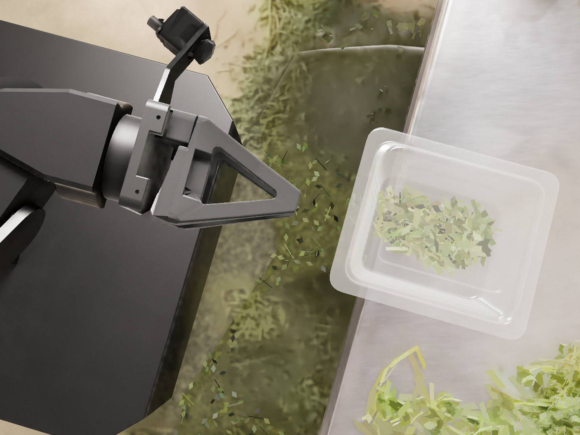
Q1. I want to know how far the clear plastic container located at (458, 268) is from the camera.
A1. About 39.6cm.

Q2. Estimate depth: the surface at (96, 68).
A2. About 102.4cm.

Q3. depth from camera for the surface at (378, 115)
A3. About 116.0cm.

